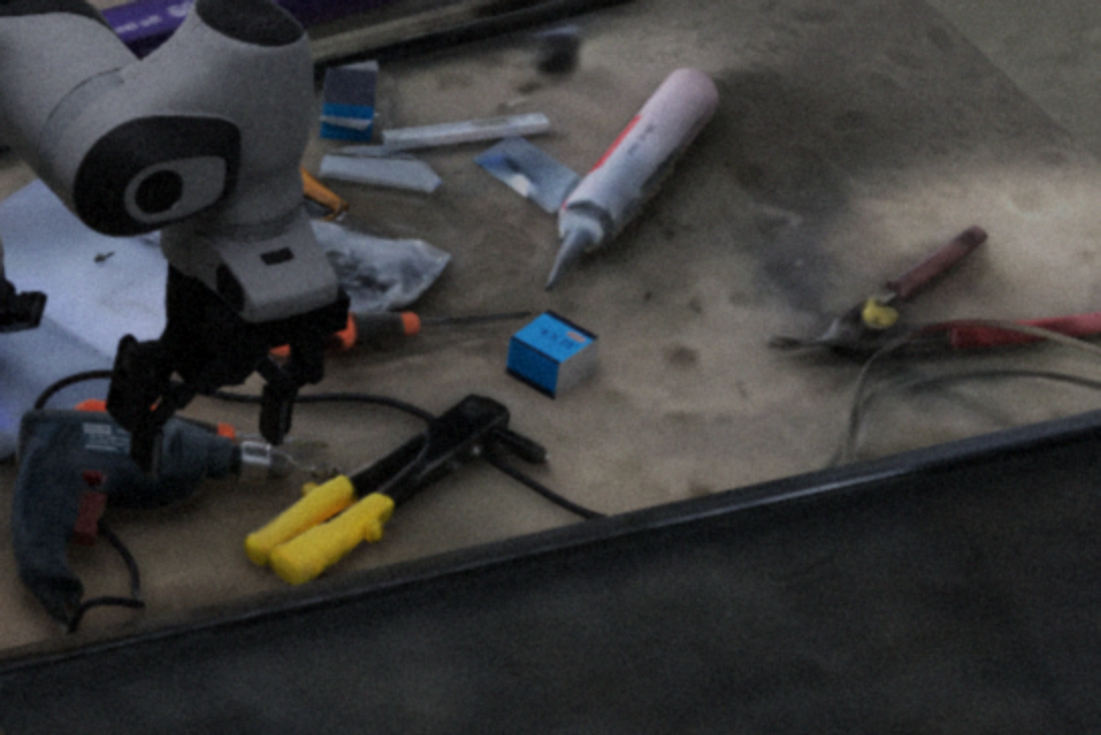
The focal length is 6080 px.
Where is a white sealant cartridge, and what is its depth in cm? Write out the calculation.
Pixel: (589, 219)
Opposite edges: (599, 161), (647, 201)
Span in the image = √((647 - 599)² + (201 - 161)²) = 62 px
Real span ≈ 4.8 cm
Depth = focal length · real span / span in the image = 6080 · 4.8 / 62 = 470.7 cm
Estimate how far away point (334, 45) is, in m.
4.877
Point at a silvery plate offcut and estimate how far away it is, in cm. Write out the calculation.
Pixel: (367, 169)
Opposite edges: (321, 163), (440, 179)
Span in the image = √((440 - 321)² + (179 - 163)²) = 120 px
Real span ≈ 9.4 cm
Depth = focal length · real span / span in the image = 6080 · 9.4 / 120 = 476.3 cm
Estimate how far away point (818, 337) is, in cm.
463.3
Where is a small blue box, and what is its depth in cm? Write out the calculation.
Pixel: (563, 365)
Opposite edges: (515, 334), (588, 375)
Span in the image = √((588 - 515)² + (375 - 334)²) = 84 px
Real span ≈ 6.6 cm
Depth = focal length · real span / span in the image = 6080 · 6.6 / 84 = 477.7 cm
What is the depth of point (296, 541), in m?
4.348
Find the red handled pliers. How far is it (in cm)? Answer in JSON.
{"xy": [875, 316], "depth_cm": 463.7}
